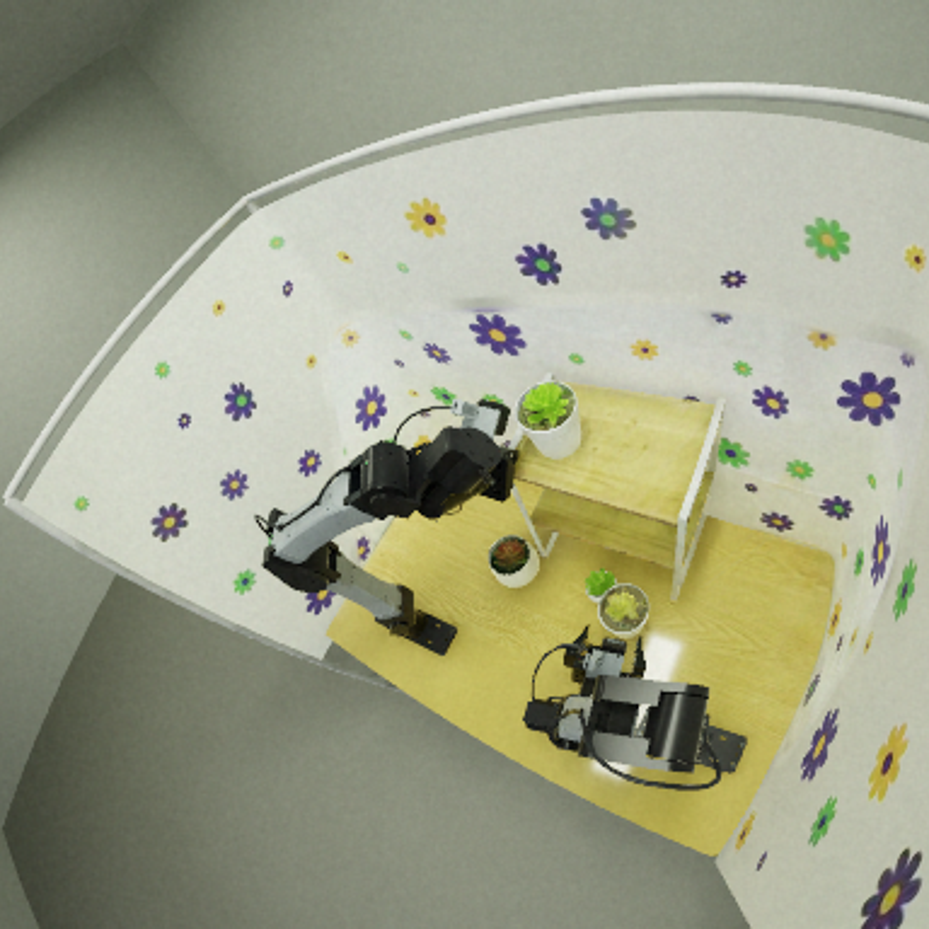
- How far off is the pale green succulent @ column 625, row 610 from whoever took this picture (cm)? A rough figure will do. Write numbers in words.
- seventy-four centimetres
- Hey, how wide's the bright green succulent @ column 535, row 414 (cm)? A rough figure will do. Write numbers in words.
- nine centimetres
- So how far is the red green succulent @ column 514, row 550 from the pale green succulent @ column 625, row 610 (cm)? A rough figure will do. Write numbers in words.
- twenty-six centimetres
- Edge to edge, how wide is the red green succulent @ column 514, row 550 (cm)? A rough figure will do. Write numbers in words.
- eleven centimetres
- In this image, which is closer: the bright green succulent @ column 535, row 414 or the red green succulent @ column 514, row 550?
- the bright green succulent
